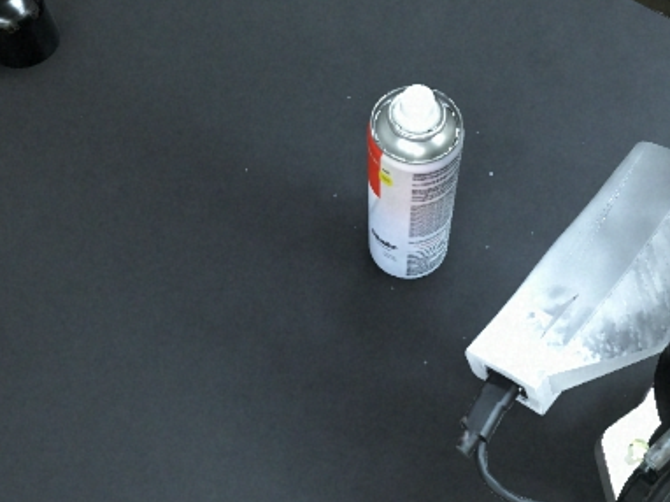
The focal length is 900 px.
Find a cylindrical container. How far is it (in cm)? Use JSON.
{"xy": [425, 137], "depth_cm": 46.8}
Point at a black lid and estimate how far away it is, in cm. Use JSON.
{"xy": [7, 11], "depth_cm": 62.0}
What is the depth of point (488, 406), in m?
0.347
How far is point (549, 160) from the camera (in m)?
0.646
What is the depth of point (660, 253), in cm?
36.7
